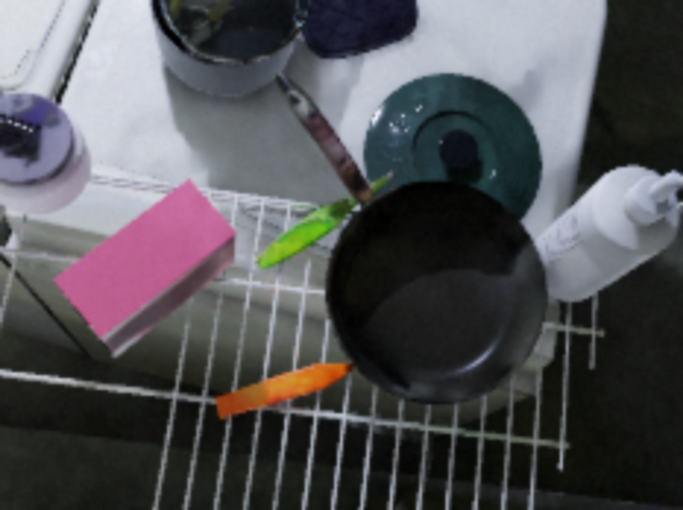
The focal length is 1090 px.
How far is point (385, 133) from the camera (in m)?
1.434
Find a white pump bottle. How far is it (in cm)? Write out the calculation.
Pixel: (590, 241)
Edge pixels: (577, 202), (632, 268)
Span in the image = √((632 - 577)² + (268 - 202)²) = 86 px
Real span ≈ 7.4 cm
Distance from the camera = focal length · real span / span in the image = 1090 · 7.4 / 86 = 93.8 cm
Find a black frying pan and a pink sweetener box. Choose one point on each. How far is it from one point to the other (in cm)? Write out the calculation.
Black frying pan: at (432, 335), depth ≈ 106.2 cm
Pink sweetener box: at (162, 238), depth ≈ 92.2 cm
Gap across the image ≈ 25.5 cm
Depth gap = 106.2 - 92.2 = 14.0 cm
Straight-line distance = √(gap across the image² + depth gap²) = √(25.5² + 14.0²) = 29.1 cm
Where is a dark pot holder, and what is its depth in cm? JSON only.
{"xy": [350, 16], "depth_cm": 148.8}
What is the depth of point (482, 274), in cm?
108.5
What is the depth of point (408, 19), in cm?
150.0
